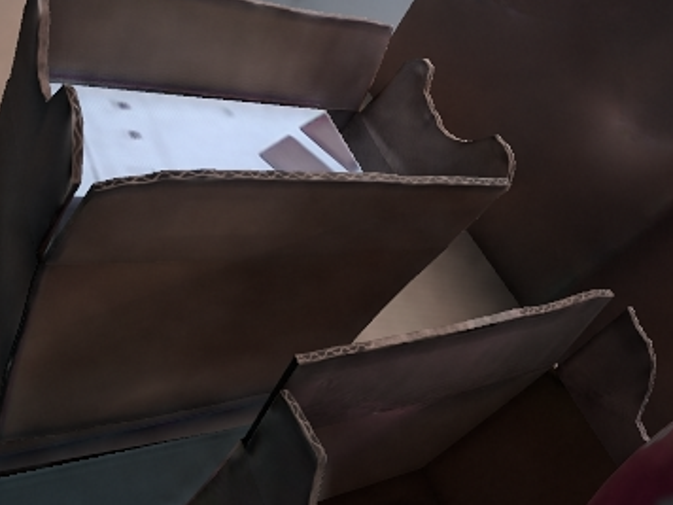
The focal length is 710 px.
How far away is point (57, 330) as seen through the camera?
289mm

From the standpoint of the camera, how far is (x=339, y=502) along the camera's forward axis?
0.456 metres

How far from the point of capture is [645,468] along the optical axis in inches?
8.28

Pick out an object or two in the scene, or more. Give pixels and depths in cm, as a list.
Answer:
- brown cardboard box (176, 288): 30.1 cm

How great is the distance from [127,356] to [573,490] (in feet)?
0.859

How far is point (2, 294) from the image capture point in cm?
29.9

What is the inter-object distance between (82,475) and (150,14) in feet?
0.828

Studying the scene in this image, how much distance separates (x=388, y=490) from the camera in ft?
1.579

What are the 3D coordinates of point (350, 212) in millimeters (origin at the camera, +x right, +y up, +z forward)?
(6, 17, 305)

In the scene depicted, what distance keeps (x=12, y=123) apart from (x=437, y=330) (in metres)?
0.204

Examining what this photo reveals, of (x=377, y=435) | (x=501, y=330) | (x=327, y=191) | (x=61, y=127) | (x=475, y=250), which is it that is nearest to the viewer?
(x=61, y=127)

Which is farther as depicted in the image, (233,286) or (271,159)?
(271,159)

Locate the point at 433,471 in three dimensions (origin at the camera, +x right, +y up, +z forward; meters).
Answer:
(0.065, -0.150, 0.499)

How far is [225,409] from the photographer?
0.480 metres

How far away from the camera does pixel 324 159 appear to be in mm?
372

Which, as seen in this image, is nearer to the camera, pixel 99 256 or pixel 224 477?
pixel 99 256

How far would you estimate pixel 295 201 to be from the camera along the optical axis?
0.911 ft

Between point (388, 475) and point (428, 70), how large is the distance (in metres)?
0.262
